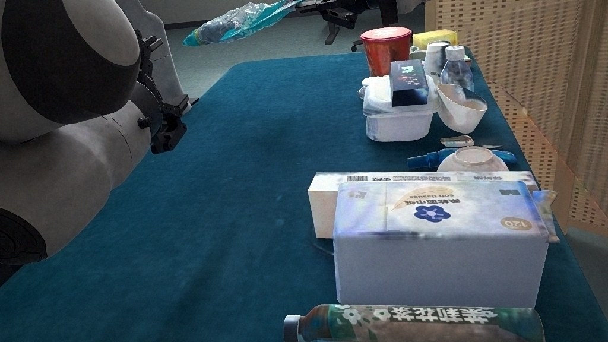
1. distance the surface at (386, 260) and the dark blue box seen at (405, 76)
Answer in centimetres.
Around 46.9 centimeters
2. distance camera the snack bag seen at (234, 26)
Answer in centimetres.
Around 79.9 centimeters
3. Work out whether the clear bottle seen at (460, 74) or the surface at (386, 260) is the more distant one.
The clear bottle seen at (460, 74)
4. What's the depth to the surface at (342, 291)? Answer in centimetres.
Around 50.2 centimeters
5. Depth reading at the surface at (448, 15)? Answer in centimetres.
Around 147.0 centimeters
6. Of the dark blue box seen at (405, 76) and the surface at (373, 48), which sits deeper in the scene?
The surface at (373, 48)
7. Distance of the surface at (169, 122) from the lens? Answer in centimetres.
Around 60.0 centimeters
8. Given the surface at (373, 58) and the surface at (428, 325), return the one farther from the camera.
The surface at (373, 58)
